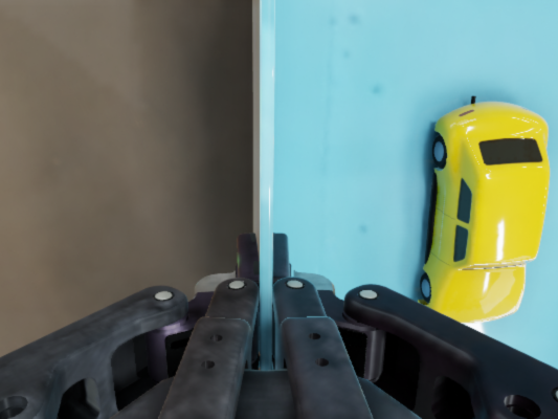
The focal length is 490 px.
Prompt: From the camera, how far is the yellow toy car seen at (463,224), in centimeters? Answer in a sentence.
Response: The depth of the yellow toy car seen at (463,224) is 21.2 cm.

Prompt: i need the depth for the surface at (439,64)
(Unit: centimeters) Answer in a sentence.
Response: From where the picture was taken, the surface at (439,64) is about 21.5 cm away.

Prompt: i need the depth for the surface at (204,113)
(Unit: centimeters) Answer in a sentence.
Response: The surface at (204,113) lies at roughly 26.5 cm from the camera.

Prompt: camera to the surface at (347,283) distance pls
(Unit: centimeters) Answer in a sentence.
Response: Along the camera's viewing axis, the surface at (347,283) is 24.5 cm out.

Prompt: depth of the surface at (188,267)
(Unit: centimeters) Answer in a sentence.
Response: The estimated depth of the surface at (188,267) from the camera is 29.3 cm.

Prompt: What's the camera's distance to the surface at (266,189), in centimeters? Answer in a sentence.
Response: From the viewpoint of this photo, the surface at (266,189) is 11.8 cm away.

Prompt: Which object lies further away from the lens, the surface at (556,124) or the surface at (356,368)? Answer in a sentence.
Response: Comparing the surface at (556,124) with the surface at (356,368), the object at greater depth is the surface at (556,124).

